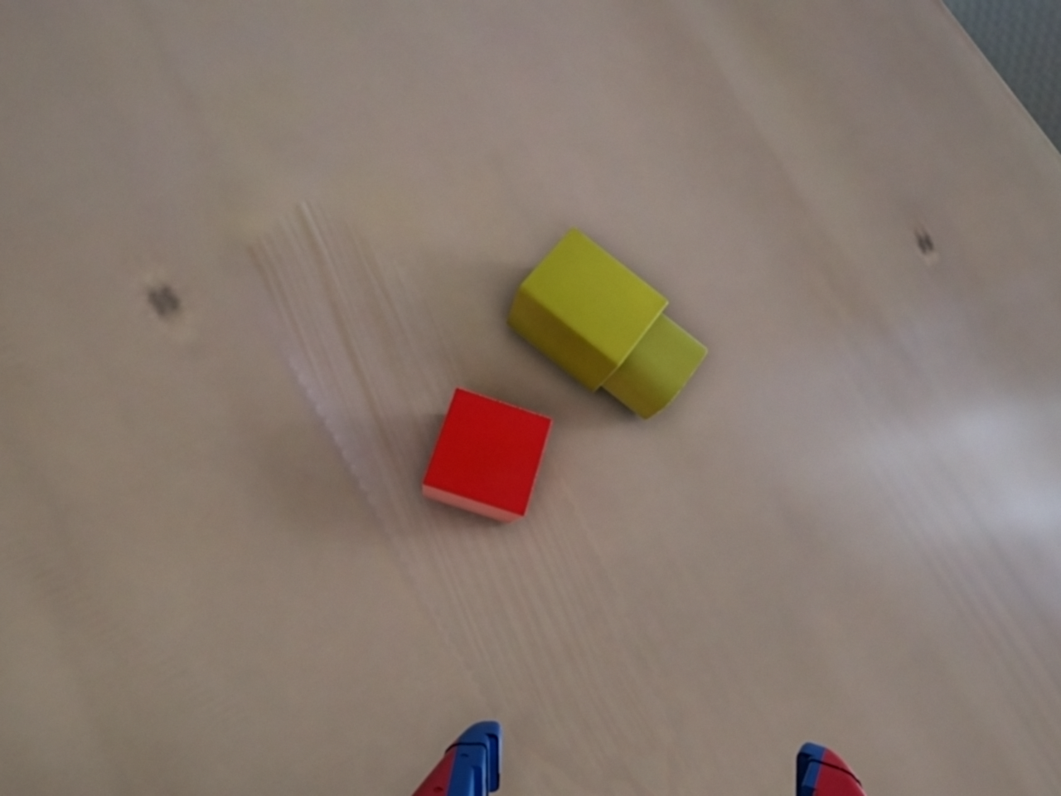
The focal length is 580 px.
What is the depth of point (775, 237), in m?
0.247
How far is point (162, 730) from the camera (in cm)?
16.3
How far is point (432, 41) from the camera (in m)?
0.244
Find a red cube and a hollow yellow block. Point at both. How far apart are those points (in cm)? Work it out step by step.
Red cube: pixel (474, 456), depth ≈ 16.8 cm
Hollow yellow block: pixel (566, 299), depth ≈ 18.6 cm
Offset across the image ≈ 5.6 cm
Depth offset = 18.6 − 16.8 = 1.8 cm
Straight-line distance = √(offset across the image² + depth offset²) = √(5.6² + 1.8²) = 5.9 cm
